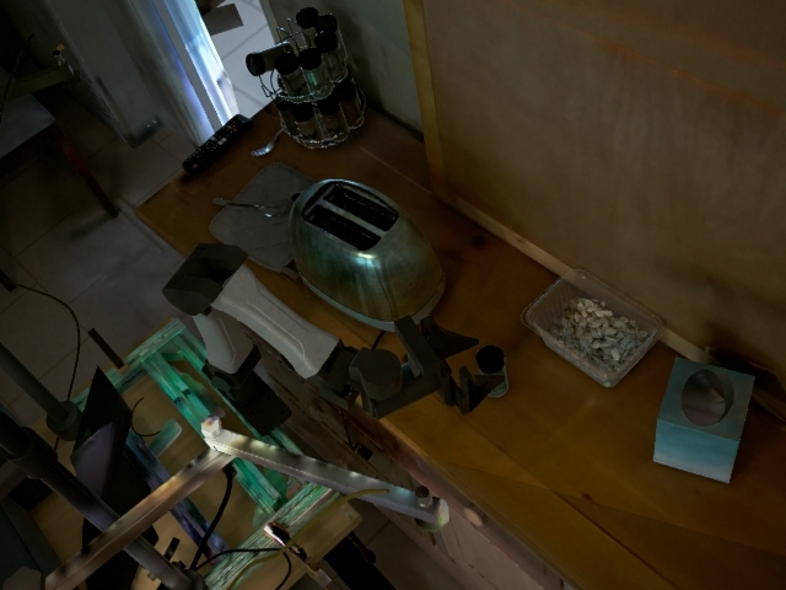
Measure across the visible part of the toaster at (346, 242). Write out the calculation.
Physical size ≈ 29.6 cm
Endpoints: (292, 206), (437, 303)
Apparent size = √((437 - 292)² + (303 - 206)²) = 174 px
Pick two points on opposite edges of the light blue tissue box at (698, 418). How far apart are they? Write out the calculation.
Physical size ≈ 11.0 cm
Endpoints: (660, 409), (742, 429)
Apparent size = √((742 - 660)² + (429 - 409)²) = 84 px
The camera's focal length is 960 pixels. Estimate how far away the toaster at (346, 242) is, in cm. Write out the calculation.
Depth = focal length · physical size / apparent size = 960 · 29.6 / 174 = 163.3 cm
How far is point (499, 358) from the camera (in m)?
1.476
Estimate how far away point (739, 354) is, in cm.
140.4
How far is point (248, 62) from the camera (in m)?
1.820
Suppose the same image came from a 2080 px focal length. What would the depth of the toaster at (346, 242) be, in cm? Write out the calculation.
Depth = focal length · physical size / apparent size = 2080 · 29.6 / 174 = 353.8 cm
